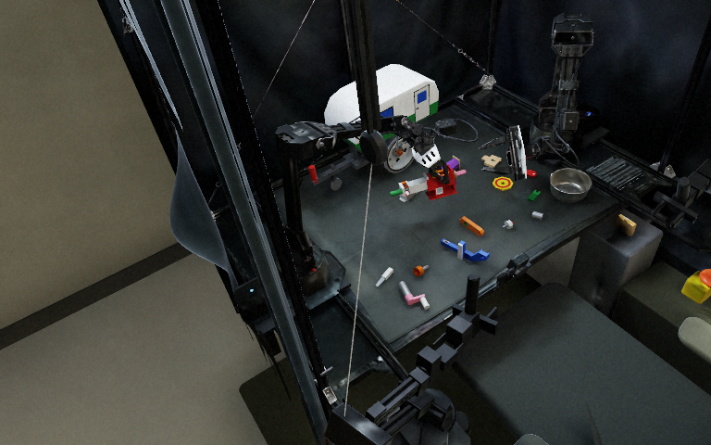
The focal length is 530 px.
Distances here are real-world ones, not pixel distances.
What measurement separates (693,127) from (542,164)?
1.367 ft

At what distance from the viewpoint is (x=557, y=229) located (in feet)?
4.875

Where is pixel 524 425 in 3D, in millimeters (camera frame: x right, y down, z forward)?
(407, 490, 1268)

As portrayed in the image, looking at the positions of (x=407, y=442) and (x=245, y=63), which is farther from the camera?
(x=245, y=63)

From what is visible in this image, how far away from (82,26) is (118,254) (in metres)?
1.037

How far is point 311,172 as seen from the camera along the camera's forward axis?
5.291 ft

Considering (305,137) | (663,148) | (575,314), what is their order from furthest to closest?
(663,148), (575,314), (305,137)

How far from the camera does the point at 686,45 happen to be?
136.9 centimetres

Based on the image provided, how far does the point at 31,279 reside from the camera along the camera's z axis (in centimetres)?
228.9

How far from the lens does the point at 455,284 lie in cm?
138.8

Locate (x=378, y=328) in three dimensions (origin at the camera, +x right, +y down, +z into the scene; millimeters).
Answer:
(57, 265, 1316)

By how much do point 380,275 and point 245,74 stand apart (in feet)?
2.253

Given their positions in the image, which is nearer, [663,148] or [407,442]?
[407,442]

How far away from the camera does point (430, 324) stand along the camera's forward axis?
4.293ft

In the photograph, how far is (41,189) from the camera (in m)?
2.105

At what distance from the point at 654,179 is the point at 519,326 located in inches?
24.49

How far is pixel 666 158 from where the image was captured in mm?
1540

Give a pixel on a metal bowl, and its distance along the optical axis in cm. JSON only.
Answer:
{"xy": [572, 183], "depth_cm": 161.0}
